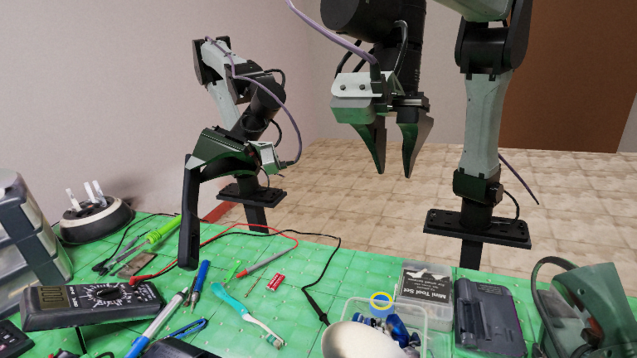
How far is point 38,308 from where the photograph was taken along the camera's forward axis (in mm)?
458

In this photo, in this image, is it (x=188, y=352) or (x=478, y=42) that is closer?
(x=188, y=352)

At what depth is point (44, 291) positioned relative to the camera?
49.7 cm

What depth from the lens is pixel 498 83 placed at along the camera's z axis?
0.514 meters

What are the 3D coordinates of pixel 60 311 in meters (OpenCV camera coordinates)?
(-0.383, 0.197, 0.468)

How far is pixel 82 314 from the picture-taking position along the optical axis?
19.13 inches

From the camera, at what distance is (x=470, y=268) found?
739 mm

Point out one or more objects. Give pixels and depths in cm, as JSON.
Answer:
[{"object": "black multimeter", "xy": [113, 297], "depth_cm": 53.5}, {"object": "green handled soldering iron", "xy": [162, 229], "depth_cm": 76.1}, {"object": "brown rectangular plate", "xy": [130, 269], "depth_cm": 69.5}, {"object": "black remote control", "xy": [192, 219], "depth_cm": 55.9}, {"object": "round black holder", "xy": [85, 229], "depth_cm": 81.5}]

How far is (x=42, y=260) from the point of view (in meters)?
0.643

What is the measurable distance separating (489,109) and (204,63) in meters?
0.688

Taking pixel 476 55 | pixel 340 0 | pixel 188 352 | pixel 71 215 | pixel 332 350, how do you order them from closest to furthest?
pixel 332 350 < pixel 340 0 < pixel 188 352 < pixel 476 55 < pixel 71 215

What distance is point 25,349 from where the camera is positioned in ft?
1.768

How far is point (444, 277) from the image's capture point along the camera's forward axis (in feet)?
1.819

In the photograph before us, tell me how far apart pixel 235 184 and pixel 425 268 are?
655mm

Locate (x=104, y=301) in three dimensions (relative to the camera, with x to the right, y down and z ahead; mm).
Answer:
(-356, 203, 523)

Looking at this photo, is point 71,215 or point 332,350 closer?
point 332,350

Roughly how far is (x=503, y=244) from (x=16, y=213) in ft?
3.155

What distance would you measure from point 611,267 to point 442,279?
225 mm
